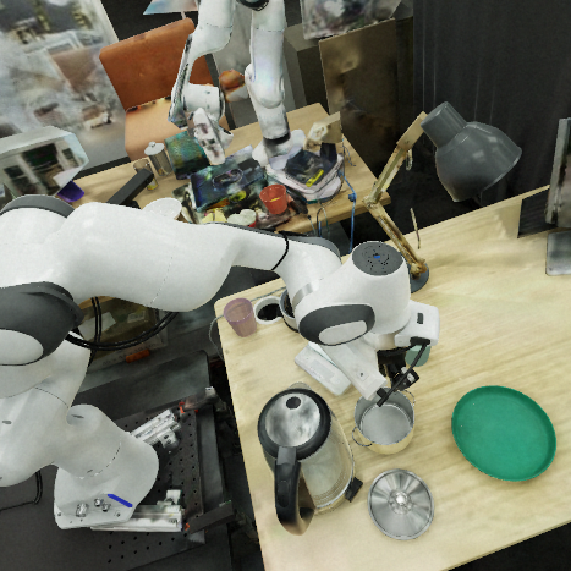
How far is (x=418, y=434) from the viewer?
3.060 ft

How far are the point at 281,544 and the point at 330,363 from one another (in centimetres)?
36.7

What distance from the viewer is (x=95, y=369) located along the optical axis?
2077mm

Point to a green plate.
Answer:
(494, 443)

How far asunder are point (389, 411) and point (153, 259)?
662 millimetres

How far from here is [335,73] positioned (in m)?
2.052

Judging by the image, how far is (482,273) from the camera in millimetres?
1153

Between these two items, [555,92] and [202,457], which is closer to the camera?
[202,457]

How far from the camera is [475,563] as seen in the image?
139.8 centimetres

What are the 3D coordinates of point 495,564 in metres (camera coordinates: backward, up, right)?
(-1.385, -0.815, 0.620)

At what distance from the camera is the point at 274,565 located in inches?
33.28

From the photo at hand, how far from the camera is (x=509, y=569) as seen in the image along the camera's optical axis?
1.370 meters

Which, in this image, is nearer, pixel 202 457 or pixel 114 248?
pixel 114 248

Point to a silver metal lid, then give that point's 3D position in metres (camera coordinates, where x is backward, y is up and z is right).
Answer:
(404, 508), at (-0.847, -0.398, 0.215)

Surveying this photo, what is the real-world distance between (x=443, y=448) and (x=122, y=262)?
720 millimetres

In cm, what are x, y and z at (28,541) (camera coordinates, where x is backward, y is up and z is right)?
(-102.9, -53.8, -54.3)

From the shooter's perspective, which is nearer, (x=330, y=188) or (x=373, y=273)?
(x=373, y=273)

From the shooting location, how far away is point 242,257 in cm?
66.9

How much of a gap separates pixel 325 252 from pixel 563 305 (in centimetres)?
68.0

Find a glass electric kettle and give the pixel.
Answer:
[302,487]

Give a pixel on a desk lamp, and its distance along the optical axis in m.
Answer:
[478, 155], 0.744 m
